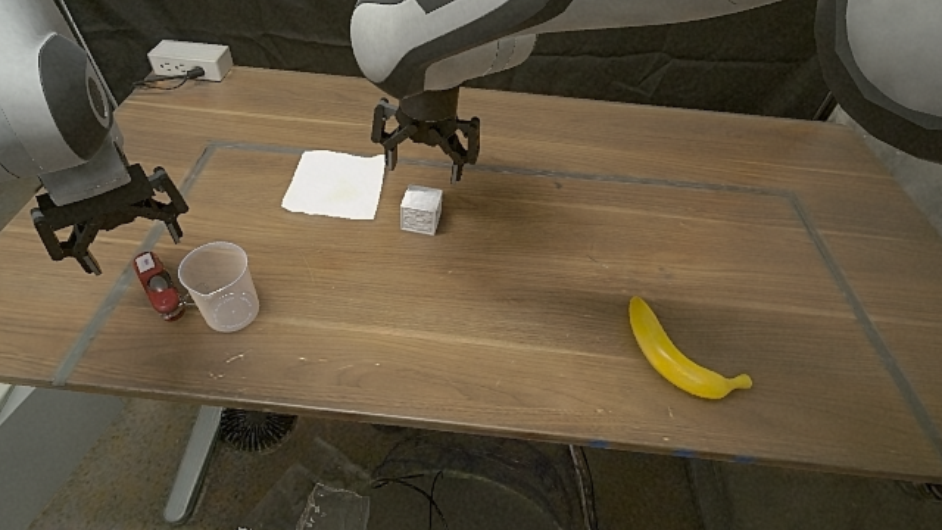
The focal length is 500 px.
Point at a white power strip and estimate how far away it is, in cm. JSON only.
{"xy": [200, 64], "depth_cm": 100.2}
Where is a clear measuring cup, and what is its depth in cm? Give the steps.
Pixel: (212, 264)
Opposite edges: (200, 247), (248, 323)
Span in pixels = sqrt((248 - 200)^2 + (323 - 247)^2) = 90 px
Physical span ≈ 11.3 cm
Depth = focal length * physical span / span in pixels = 500 * 11.3 / 90 = 62.8 cm
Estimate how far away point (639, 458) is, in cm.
143.3
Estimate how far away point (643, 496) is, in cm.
136.4
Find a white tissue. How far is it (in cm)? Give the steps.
Pixel: (345, 178)
Opposite edges: (293, 179), (381, 188)
Span in pixels = sqrt((381 - 293)^2 + (188 - 179)^2) = 88 px
Physical span ≈ 14.8 cm
Depth = focal length * physical span / span in pixels = 500 * 14.8 / 88 = 84.1 cm
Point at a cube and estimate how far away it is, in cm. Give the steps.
Pixel: (417, 209)
Opposite edges: (416, 232), (424, 187)
Span in pixels = sqrt((424 - 416)^2 + (232 - 187)^2) = 46 px
Physical span ≈ 7.1 cm
Depth = focal length * physical span / span in pixels = 500 * 7.1 / 46 = 77.2 cm
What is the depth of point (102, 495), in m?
1.291
